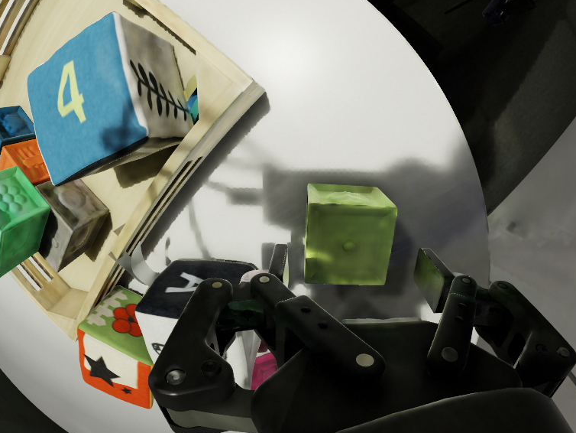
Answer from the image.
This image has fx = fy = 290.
the grey block near (74, 202) distance from lens:
0.195 m
deeper of the square toy near (91, 99) and the spot at (461, 109):
the spot at (461, 109)
the spot at (437, 245) depth estimate:
0.225 m
which nearer the spot at (88, 148) vs the spot at (216, 399):
the spot at (216, 399)
true distance the square toy near (91, 99) to the spot at (147, 428):
0.504 m
